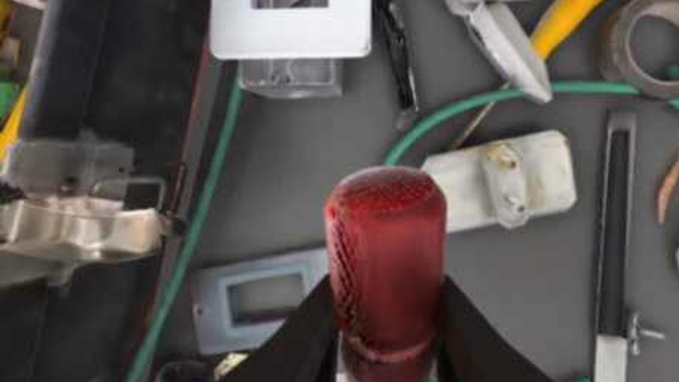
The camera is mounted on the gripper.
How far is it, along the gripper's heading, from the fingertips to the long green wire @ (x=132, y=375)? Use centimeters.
5.0 cm.
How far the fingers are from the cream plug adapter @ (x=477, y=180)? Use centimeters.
11.8 cm.
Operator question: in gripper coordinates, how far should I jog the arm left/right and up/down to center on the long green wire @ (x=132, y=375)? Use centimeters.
Left: 11.6 cm, down: 9.8 cm.
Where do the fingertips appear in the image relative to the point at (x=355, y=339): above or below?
Above.
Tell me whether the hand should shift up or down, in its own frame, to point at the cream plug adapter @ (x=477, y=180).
Down.
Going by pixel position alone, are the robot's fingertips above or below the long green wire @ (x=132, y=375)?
Above.
